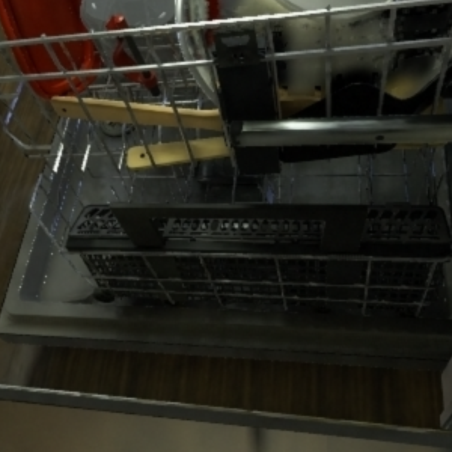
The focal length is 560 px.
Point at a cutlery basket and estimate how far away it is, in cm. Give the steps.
Location: (139, 219)
Endpoints: (74, 222), (450, 232)
Size in pixels = √((450 - 74)² + (232 - 222)²) = 376 px
Real size ≈ 44.8 cm
Distance = focal length · real size / size in pixels = 560 · 44.8 / 376 = 66.7 cm
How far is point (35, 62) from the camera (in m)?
0.60
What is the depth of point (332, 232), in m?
0.59
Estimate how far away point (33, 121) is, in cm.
144.8
